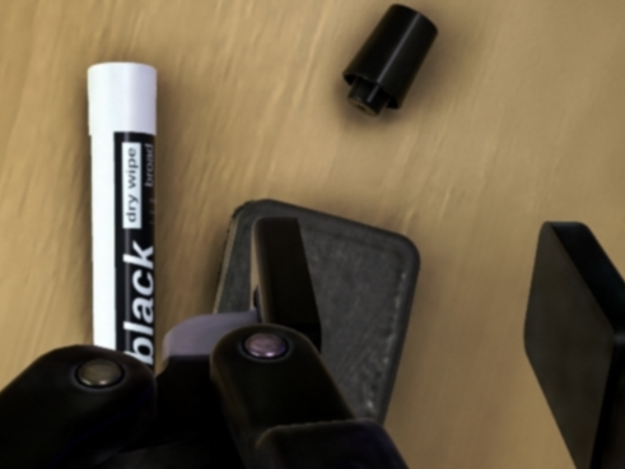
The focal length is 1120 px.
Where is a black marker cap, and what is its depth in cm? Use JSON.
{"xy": [369, 72], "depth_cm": 29.2}
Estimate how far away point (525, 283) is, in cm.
30.9
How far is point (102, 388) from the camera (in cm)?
11.7
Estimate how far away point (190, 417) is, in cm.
12.1
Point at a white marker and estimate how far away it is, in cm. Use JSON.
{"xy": [126, 292], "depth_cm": 29.0}
